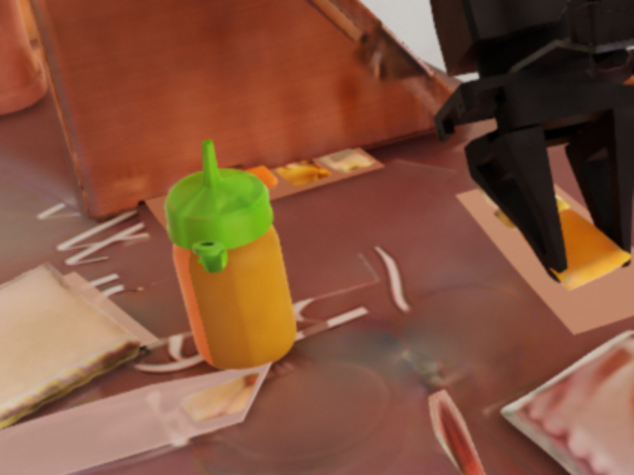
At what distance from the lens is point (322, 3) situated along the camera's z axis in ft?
2.69

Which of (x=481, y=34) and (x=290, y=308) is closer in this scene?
(x=481, y=34)

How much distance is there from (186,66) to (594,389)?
40.7 centimetres

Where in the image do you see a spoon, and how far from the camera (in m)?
(465, 454), 0.469 m

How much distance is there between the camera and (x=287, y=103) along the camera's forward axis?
850 millimetres

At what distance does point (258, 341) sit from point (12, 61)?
55.4 cm

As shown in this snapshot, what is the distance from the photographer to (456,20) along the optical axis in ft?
1.74

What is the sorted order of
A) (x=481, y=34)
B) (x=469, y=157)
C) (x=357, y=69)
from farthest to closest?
(x=357, y=69) → (x=469, y=157) → (x=481, y=34)

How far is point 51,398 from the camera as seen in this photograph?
25.03 inches

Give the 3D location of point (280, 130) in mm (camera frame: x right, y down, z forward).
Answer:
(-29, -87, 859)

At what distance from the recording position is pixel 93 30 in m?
0.78

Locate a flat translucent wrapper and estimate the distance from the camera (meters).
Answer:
[209,402], 0.610 meters

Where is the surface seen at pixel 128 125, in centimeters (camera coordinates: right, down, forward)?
(-14.4, -8.6, 81.8)

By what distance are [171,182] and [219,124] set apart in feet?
0.20

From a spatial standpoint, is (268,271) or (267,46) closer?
(268,271)

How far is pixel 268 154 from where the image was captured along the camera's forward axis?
0.86m

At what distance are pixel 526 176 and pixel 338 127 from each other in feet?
1.26

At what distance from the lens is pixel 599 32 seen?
440 mm

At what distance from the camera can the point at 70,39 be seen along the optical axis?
0.77 meters
